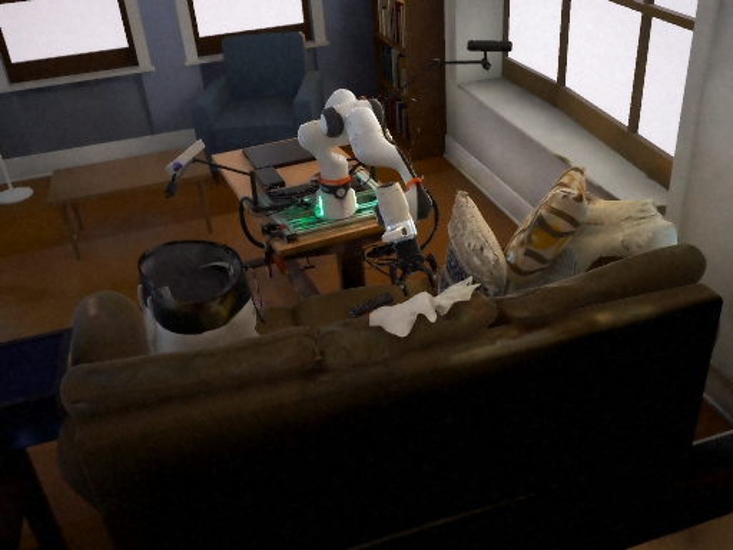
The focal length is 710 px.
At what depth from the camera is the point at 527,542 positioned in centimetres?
238.9

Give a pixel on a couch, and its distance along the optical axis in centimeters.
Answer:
(199, 377), 188.9 centimeters

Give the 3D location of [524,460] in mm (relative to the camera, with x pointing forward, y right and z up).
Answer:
(2249, 498, -583)

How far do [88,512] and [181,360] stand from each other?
1.099m

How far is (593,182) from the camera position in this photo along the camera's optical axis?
3422 millimetres

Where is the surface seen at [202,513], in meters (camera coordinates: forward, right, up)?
(2.006, -0.460, -0.669)

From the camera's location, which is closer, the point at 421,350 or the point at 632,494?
the point at 421,350

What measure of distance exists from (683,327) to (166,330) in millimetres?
1562

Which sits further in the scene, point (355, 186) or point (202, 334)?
point (355, 186)

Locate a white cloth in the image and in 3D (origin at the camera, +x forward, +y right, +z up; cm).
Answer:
[421,302], at (201.7, 15.6, -7.9)

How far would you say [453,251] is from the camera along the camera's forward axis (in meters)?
2.526

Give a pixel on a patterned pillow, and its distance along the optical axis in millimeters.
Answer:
[537, 245], 2402 millimeters

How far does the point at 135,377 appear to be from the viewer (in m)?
1.863

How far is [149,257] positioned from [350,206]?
2.769 feet

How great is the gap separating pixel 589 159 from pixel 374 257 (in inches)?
73.91

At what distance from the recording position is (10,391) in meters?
1.992

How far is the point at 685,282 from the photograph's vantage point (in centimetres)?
224.2

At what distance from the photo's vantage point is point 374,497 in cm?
215.4

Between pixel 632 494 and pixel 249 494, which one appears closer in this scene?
pixel 249 494

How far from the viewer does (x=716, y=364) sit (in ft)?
9.318
